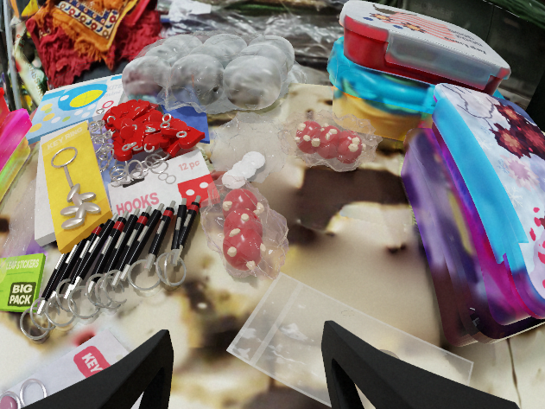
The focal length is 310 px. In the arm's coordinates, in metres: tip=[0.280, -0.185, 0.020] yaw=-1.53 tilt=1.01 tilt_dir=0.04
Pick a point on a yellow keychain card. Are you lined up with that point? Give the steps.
Yellow keychain card: pixel (72, 180)
Going straight down, the gripper lands at: (247, 372)
Error right in the image: about -0.158 m
Error up in the image: about 0.153 m
Image right, in the arm's axes = (cos(yaw), sin(yaw)) = (cos(-1.53), sin(-1.53)) = (0.041, -0.999)
Image up, in the arm's axes = (-sin(yaw), cos(yaw)) = (0.999, 0.041)
Move = error right * image right + error up * image up = -0.158 * (0.041, -0.999) + 0.153 * (0.999, 0.041) = (0.146, 0.164) m
New position = tip + move = (0.280, -0.185) + (0.146, 0.164) = (0.426, -0.021) m
Distance to move = sqrt(0.146^2 + 0.164^2) = 0.220 m
Lined up (within 0.02 m)? 0.220 >= 0.02, so no
